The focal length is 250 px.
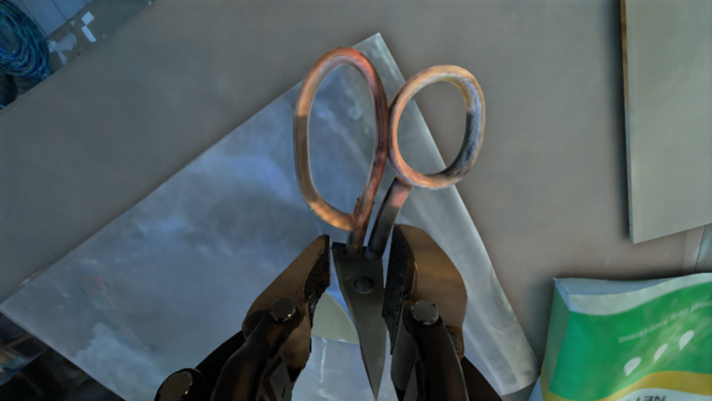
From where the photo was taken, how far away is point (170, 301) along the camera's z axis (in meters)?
0.214

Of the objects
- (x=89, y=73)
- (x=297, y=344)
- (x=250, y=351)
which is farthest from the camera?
(x=89, y=73)

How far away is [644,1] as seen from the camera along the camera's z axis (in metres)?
0.110

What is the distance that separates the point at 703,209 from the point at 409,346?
0.204 m

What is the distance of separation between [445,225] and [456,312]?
82 millimetres

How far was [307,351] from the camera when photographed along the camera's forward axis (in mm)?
93

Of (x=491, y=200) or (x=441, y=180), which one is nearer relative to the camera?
(x=441, y=180)

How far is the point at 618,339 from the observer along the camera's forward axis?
0.521ft

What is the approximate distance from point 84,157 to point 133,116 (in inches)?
2.05

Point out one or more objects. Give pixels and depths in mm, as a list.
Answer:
- scissors (366, 285): 131 mm
- blue cable coil (35, 51): 893 mm

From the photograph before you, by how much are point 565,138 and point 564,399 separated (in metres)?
0.196

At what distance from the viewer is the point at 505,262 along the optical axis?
0.179 meters

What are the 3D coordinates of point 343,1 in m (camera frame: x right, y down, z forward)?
(-0.006, -0.097, 0.124)

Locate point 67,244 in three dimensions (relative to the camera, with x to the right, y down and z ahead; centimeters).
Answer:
(-23.1, 3.5, 20.1)

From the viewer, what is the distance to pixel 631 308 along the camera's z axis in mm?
156

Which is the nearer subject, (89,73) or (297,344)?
(297,344)

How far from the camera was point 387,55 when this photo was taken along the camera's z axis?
0.418 feet

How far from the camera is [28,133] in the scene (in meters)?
0.164
